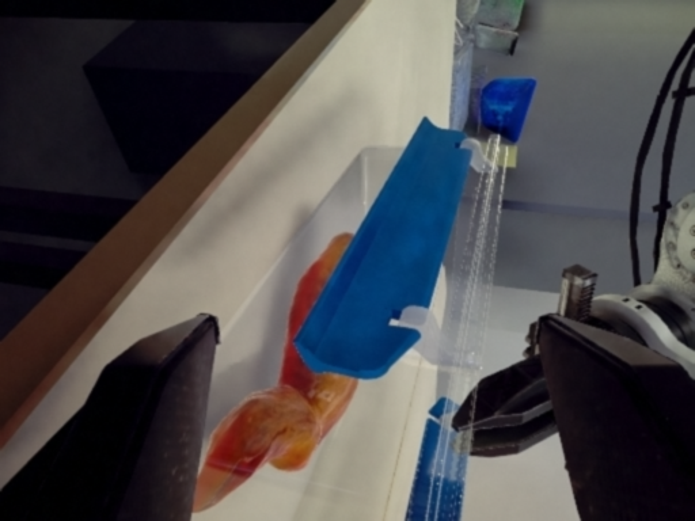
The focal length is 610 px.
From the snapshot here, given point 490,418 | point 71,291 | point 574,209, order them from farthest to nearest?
point 574,209
point 490,418
point 71,291

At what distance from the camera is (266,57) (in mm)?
1167

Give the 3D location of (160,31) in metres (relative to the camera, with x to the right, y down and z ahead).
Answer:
(-0.401, -0.491, 1.303)

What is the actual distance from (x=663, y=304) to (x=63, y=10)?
58.3 centimetres

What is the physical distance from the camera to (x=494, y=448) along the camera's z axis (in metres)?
0.278

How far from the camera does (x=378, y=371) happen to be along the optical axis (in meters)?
0.112

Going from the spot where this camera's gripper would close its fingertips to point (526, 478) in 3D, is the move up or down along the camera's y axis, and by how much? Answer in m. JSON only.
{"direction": "down", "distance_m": 0.325}

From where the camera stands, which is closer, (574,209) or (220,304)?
(220,304)

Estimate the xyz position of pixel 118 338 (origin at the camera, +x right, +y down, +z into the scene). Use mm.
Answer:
(-41, 14, 109)

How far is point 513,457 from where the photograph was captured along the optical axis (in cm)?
97.6

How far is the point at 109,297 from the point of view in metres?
0.113

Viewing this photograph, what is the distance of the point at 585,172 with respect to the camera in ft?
5.416

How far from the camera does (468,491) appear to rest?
93.2 centimetres

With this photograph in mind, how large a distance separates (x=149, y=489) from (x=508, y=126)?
1.792 m

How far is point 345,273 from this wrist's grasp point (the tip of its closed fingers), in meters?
0.034

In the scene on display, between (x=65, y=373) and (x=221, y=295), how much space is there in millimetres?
55

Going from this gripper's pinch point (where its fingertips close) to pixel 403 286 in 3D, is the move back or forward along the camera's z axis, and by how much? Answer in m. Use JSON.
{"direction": "forward", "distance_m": 0.033}

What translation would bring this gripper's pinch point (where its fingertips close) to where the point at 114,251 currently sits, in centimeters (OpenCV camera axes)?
(-5.3, -1.6, 2.3)

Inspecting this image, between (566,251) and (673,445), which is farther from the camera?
(566,251)

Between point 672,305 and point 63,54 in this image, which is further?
point 63,54

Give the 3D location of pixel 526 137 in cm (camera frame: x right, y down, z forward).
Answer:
(54.2, -37.3, 184.4)

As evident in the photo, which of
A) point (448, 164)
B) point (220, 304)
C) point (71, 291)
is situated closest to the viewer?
point (71, 291)

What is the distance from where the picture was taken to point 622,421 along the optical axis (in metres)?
0.071

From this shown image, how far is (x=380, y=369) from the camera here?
0.112 m

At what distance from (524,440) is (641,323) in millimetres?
84

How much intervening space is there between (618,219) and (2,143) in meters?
1.355

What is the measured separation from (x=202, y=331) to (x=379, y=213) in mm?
80
